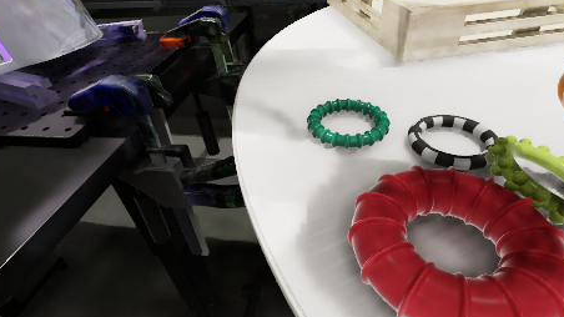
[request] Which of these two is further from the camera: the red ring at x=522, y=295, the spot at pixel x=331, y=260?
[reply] spot at pixel x=331, y=260
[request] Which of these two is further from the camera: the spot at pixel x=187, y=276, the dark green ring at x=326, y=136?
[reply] spot at pixel x=187, y=276
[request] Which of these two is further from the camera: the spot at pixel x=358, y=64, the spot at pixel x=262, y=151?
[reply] spot at pixel x=358, y=64
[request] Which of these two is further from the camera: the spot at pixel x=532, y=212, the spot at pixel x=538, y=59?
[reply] spot at pixel x=538, y=59
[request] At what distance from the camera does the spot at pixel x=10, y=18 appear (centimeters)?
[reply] 35.2
